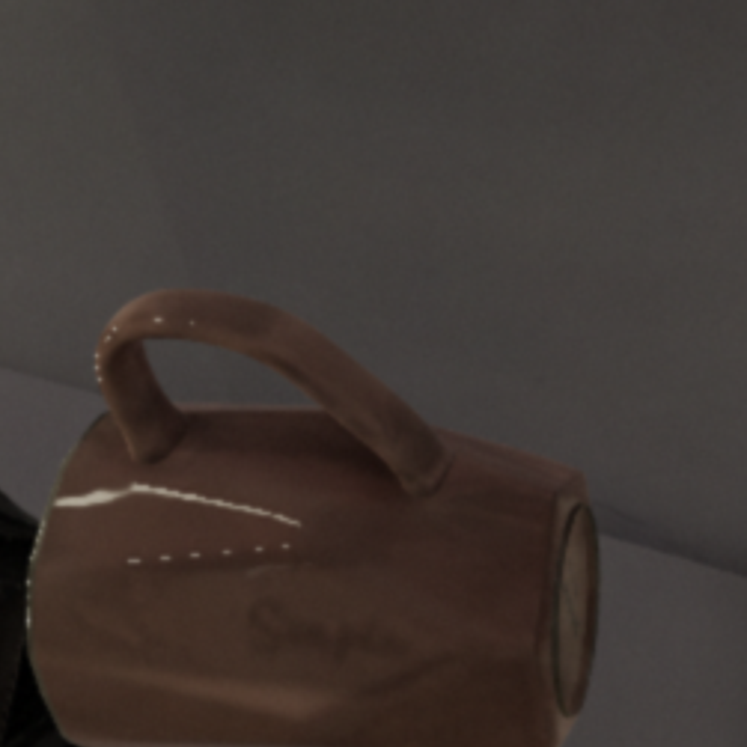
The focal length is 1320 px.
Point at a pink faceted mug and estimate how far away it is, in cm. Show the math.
Location: (305, 540)
Endpoints: (44, 513), (597, 556)
Size in the image = sqrt((597 - 44)**2 + (556 - 513)**2) = 555 px
True size ~ 12.5 cm
Depth = focal length * true size / size in the image = 1320 * 12.5 / 555 = 29.7 cm
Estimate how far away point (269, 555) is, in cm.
27.3
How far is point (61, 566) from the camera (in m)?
0.282
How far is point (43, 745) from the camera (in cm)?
33.3
